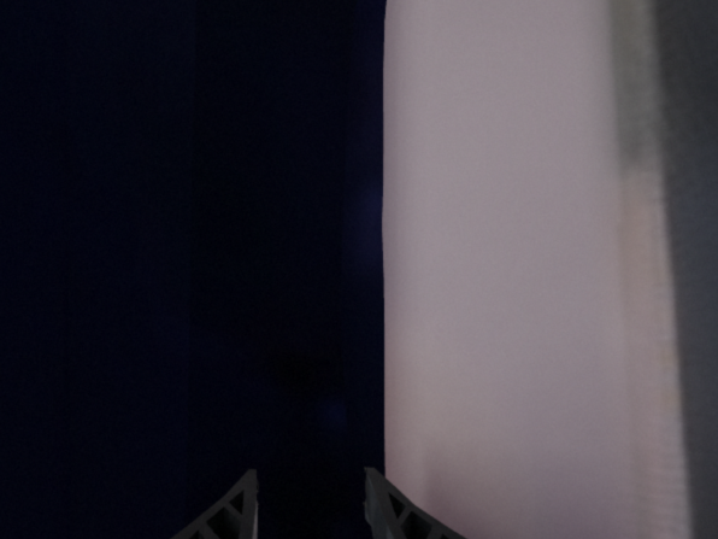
Q1. Compute the norm of the vector from the spot at <195, 116> to the spot at <170, 474>.
A) 0.070 meters
B) 0.034 meters
A1. A)

Q2. Let me know the depth of the spot at <290, 220>.
A) 0.167 meters
B) 0.307 meters
A2. A)

Q3. Depth estimate for the spot at <170, 474>, please.
A) 0.167 meters
B) 0.265 meters
A3. A)

Q4. Compute the norm of the vector from the spot at <136, 365> to the spot at <1, 34>.
A) 0.087 meters
B) 0.058 meters
C) 0.131 meters
A4. A)

Q5. Next, the distance between the spot at <290, 220> and the spot at <15, 119>.
A) 0.079 meters
B) 0.048 meters
A5. A)

Q6. What's the additional depth of the spot at <1, 34> compared with the spot at <195, 116>?
A) 0.038 meters
B) 0.130 meters
C) 0.021 meters
D) 0.070 meters
A6. A)

Q7. Camera distance of the spot at <136, 365>?
A) 0.508 meters
B) 0.176 meters
C) 0.299 meters
A7. B)

Q8. How far is the spot at <11, 246> from me, looking through this camera?
A) 0.125 meters
B) 0.078 meters
C) 0.201 meters
A8. C)

